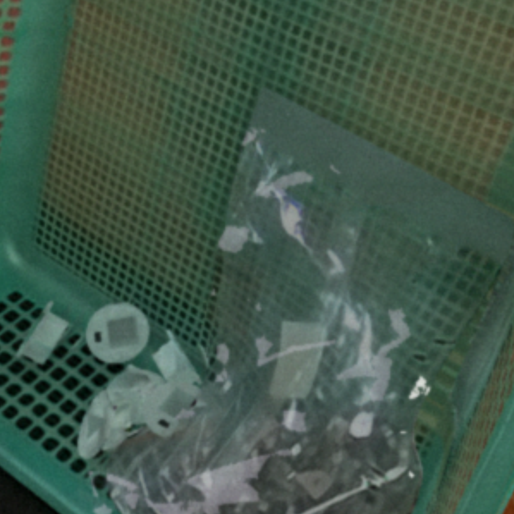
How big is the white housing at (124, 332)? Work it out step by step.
Real size ≈ 3.6 cm
Endpoints: (86, 332), (149, 332)
Apparent size = 149 - 86 = 63 px
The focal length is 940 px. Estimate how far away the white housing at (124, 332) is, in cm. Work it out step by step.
Distance = focal length × real size / apparent size = 940 × 3.6 / 63 = 53.7 cm
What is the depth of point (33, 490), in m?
0.498
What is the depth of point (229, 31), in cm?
50.1
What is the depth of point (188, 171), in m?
0.535
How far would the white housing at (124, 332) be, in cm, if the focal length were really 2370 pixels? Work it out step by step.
Distance = focal length × real size / apparent size = 2370 × 3.6 / 63 = 135.4 cm
